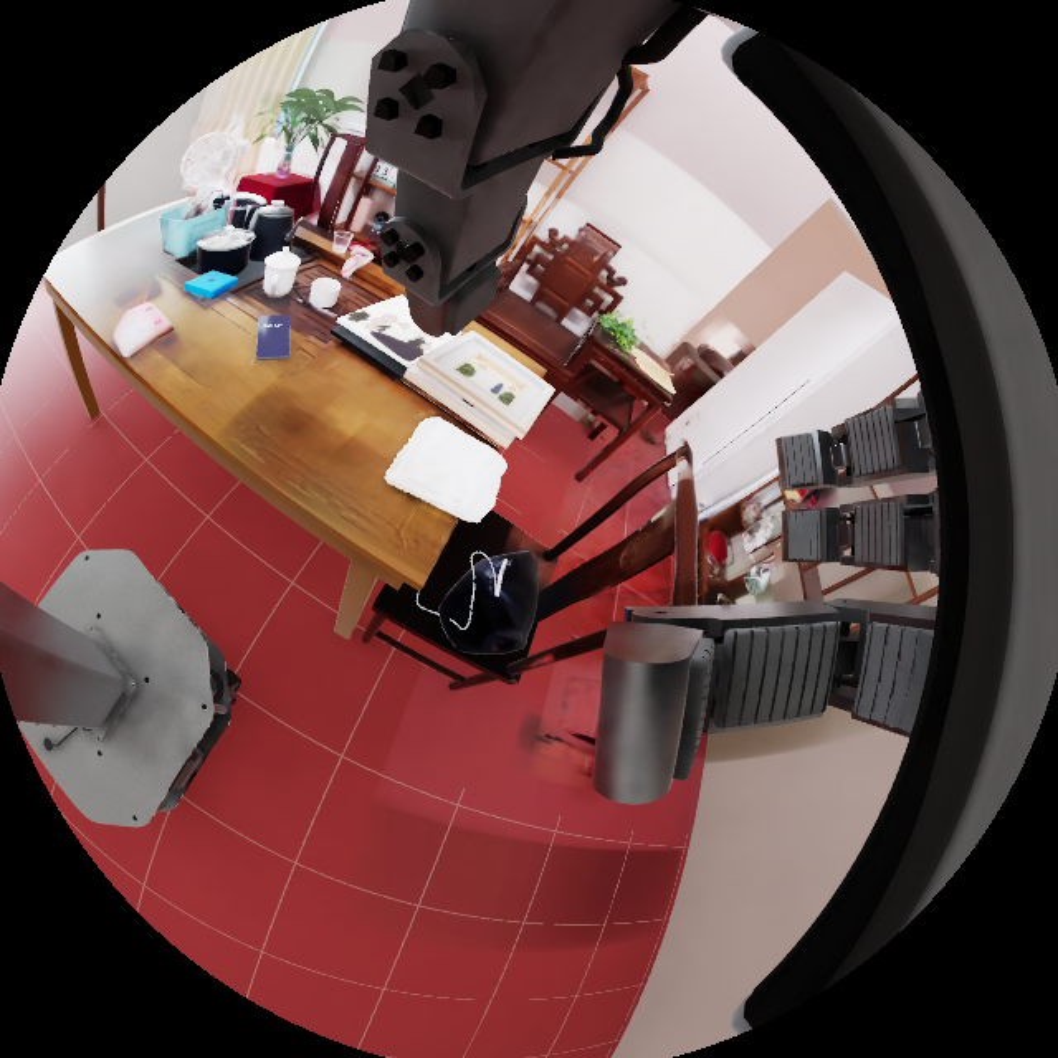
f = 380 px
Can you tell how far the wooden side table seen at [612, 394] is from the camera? roughly 188.7 centimeters
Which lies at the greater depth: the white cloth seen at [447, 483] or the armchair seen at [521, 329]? the armchair
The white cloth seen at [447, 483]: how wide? roughly 18.9 centimeters
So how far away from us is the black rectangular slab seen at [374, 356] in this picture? roughly 66.6 centimeters
